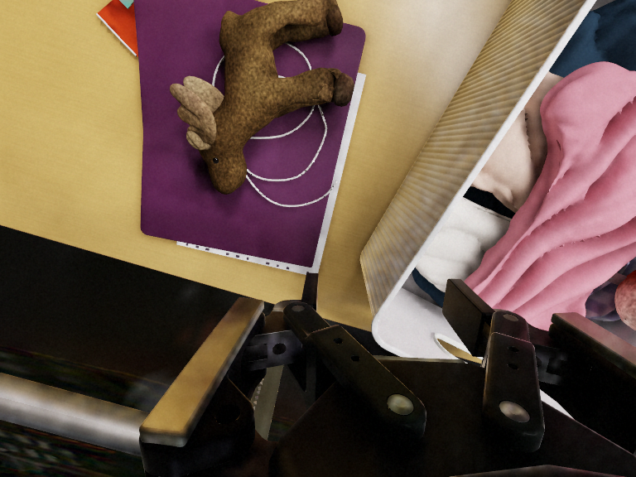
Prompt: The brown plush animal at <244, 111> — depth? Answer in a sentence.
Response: I'd estimate 0.298 metres.

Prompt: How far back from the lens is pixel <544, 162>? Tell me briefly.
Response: 0.278 metres or so.

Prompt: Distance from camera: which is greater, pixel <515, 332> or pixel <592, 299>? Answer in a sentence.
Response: It's pixel <592, 299>.

